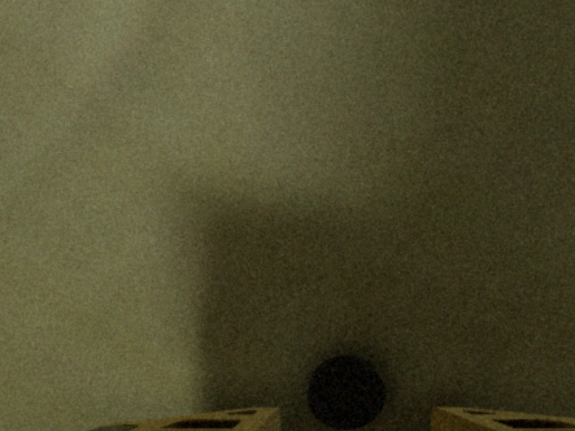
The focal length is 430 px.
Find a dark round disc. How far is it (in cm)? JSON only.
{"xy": [348, 379], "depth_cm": 10.2}
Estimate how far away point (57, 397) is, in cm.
10.6
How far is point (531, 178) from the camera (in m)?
0.096
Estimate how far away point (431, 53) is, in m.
0.090
